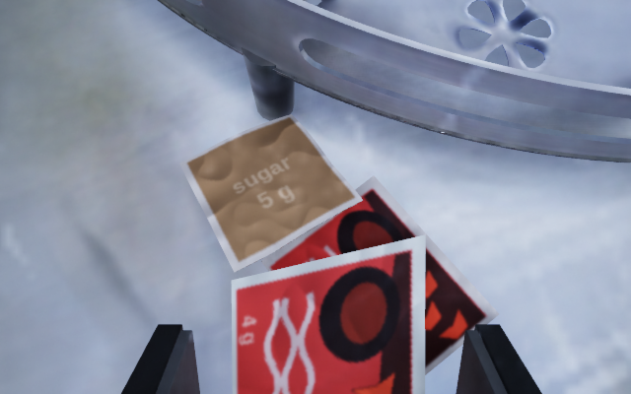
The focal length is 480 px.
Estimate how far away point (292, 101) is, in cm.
16.9
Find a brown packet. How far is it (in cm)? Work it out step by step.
Position in the image: (245, 201)
Edges: (207, 218), (326, 156)
Span in the image = sqrt((326 - 207)**2 + (218 - 156)**2) = 134 px
Real span ~ 4.5 cm
Distance from the camera = focal length * real span / span in the image = 480 * 4.5 / 134 = 16.1 cm
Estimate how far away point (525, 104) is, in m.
0.138
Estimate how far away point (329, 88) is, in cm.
13.6
